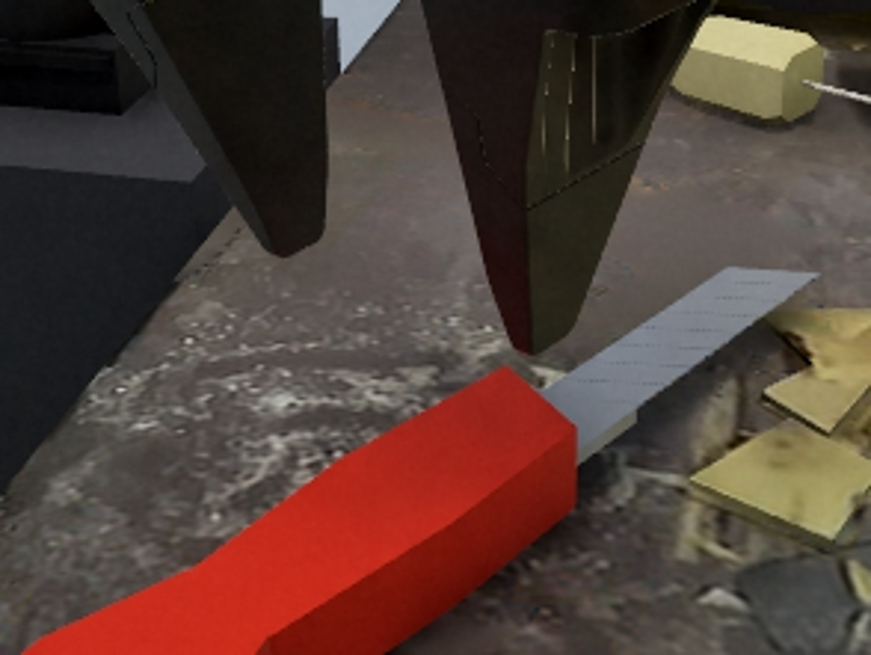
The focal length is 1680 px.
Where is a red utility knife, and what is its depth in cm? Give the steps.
Pixel: (454, 484)
Endpoints: (398, 427), (488, 577)
Size in the image = √((488 − 398)² + (577 − 427)²) = 175 px
Actual size ≈ 3.2 cm
Distance = focal length × actual size / size in the image = 1680 × 3.2 / 175 = 30.7 cm
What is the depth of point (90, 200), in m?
0.473
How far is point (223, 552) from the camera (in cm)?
27.9
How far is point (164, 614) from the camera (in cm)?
26.4
